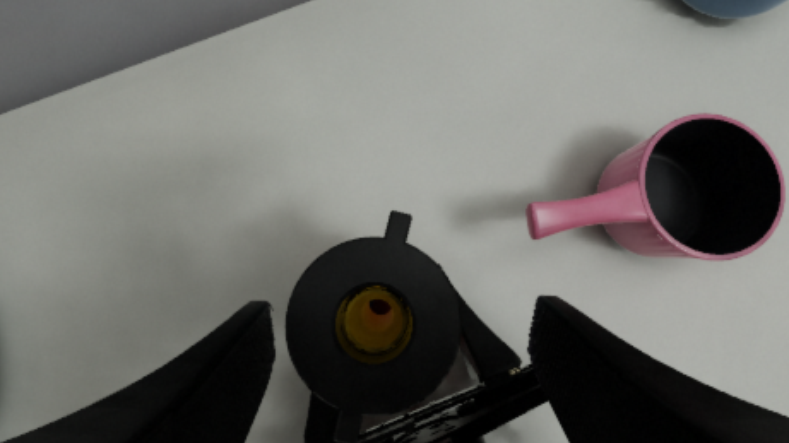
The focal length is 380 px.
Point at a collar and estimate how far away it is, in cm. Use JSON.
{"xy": [324, 279], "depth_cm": 14.6}
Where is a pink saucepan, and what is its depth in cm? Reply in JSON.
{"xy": [702, 178], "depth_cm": 26.9}
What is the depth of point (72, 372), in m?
0.251
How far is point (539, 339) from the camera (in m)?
0.114
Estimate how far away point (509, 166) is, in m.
0.274
